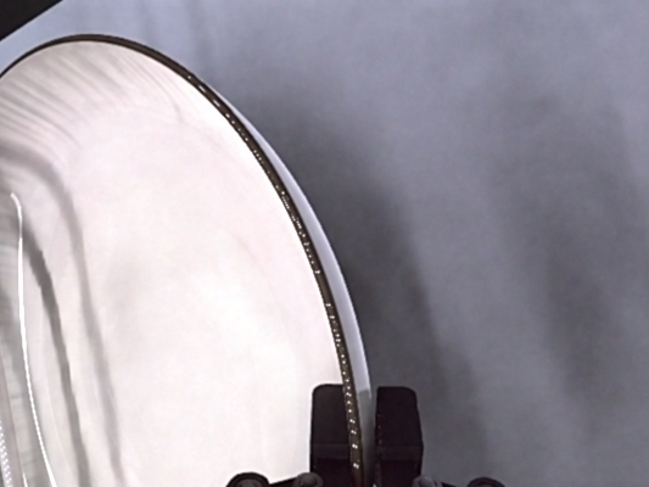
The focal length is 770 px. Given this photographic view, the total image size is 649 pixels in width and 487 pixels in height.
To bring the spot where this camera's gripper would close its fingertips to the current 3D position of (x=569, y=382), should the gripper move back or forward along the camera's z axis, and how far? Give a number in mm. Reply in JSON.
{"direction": "forward", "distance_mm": 35}

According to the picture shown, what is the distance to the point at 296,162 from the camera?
247 millimetres

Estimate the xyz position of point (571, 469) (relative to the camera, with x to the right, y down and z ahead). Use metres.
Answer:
(0.064, 0.058, 0.196)

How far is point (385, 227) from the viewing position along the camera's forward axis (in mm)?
228

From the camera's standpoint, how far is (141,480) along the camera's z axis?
22.6cm

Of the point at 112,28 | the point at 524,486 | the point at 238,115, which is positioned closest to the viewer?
the point at 238,115

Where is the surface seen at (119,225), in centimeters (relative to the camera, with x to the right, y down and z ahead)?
(-5.9, -0.5, 22.2)

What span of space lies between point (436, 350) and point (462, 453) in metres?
0.030

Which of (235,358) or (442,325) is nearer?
(235,358)

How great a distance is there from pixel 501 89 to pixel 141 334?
0.399ft

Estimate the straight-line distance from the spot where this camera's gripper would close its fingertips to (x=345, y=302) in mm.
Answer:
29

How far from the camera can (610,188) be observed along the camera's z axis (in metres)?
0.187

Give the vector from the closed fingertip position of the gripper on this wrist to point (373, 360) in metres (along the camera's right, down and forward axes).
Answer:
(0.007, 0.000, 0.072)

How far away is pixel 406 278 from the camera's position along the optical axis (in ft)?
0.735

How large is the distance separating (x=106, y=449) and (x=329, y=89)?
0.427ft

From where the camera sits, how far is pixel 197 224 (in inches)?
7.84

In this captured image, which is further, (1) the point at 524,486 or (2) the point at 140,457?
(2) the point at 140,457

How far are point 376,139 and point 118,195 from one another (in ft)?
0.252

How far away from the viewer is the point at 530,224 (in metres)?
0.200

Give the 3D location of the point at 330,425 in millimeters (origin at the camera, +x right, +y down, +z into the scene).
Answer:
(1, 34, 145)

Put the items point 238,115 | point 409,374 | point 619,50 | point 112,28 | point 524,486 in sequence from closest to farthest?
point 238,115
point 619,50
point 524,486
point 409,374
point 112,28

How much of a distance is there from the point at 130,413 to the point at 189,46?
0.129 m

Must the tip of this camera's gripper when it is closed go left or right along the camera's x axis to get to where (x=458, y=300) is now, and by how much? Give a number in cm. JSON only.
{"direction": "right", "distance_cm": 2.9}

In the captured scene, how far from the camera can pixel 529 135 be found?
199 millimetres

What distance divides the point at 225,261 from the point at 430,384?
72 mm

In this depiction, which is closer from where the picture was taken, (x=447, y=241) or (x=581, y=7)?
(x=581, y=7)

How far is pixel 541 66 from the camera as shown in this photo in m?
0.196
